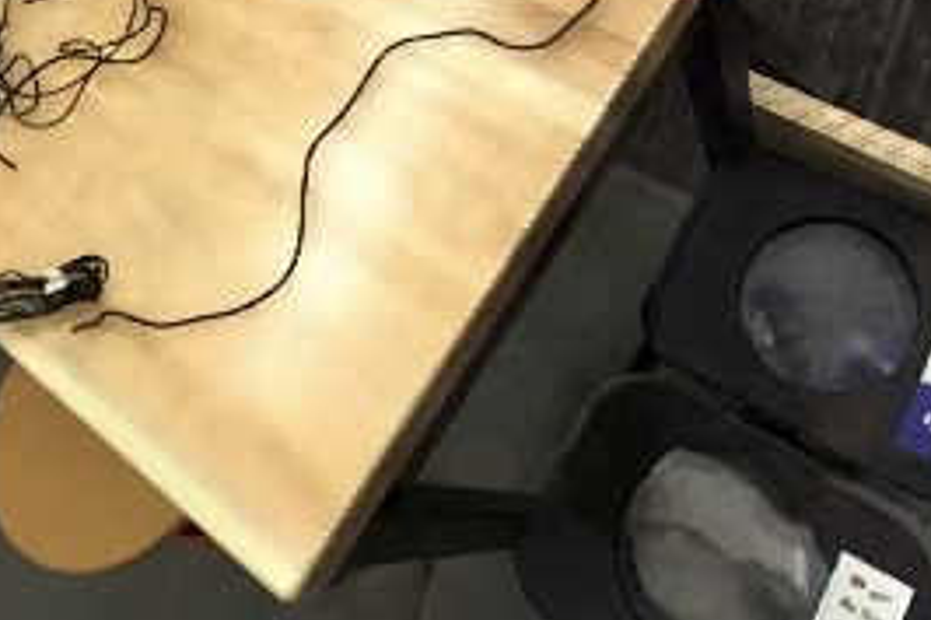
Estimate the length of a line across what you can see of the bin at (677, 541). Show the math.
Real size ≈ 20.6 cm
Edge pixels: (620, 551), (804, 551)
Size in pixels = 804 - 620 = 184 px
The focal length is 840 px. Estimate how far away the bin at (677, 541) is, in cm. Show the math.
Distance = focal length * real size / size in pixels = 840 * 20.6 / 184 = 94.0 cm
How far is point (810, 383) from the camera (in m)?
0.966
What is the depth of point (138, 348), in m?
0.624
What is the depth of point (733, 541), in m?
0.887
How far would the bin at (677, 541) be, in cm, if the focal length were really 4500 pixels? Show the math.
Distance = focal length * real size / size in pixels = 4500 * 20.6 / 184 = 503.8 cm
